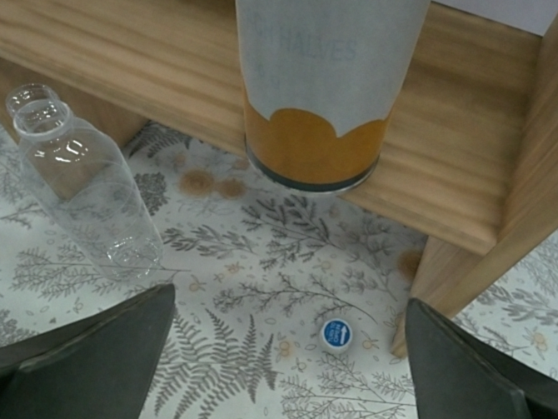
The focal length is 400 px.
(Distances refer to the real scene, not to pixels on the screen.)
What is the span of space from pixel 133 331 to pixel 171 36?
216mm

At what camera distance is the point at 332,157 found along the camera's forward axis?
180 millimetres

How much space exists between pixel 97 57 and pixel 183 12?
0.069 m

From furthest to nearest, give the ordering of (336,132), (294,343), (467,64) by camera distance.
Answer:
1. (294,343)
2. (467,64)
3. (336,132)

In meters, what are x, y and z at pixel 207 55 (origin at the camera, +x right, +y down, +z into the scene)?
(-0.044, -0.097, 0.264)

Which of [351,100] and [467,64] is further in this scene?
[467,64]

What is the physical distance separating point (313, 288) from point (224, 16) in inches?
10.02

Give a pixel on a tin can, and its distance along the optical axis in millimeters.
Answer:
(344, 16), 125 millimeters

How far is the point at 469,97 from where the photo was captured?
0.249 m

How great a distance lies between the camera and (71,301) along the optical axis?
0.396 m

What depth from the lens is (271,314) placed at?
39.0 centimetres

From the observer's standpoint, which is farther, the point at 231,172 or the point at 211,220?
the point at 231,172

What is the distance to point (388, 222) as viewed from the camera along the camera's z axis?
449 mm

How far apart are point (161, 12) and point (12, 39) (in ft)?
0.300

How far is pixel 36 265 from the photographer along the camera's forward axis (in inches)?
16.41

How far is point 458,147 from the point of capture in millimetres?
225

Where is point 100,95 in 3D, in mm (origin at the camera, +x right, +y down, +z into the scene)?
(-107, -69, 257)

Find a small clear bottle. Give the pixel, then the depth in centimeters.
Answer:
(49, 157), 26.3 centimeters

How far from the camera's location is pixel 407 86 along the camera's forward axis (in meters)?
0.253
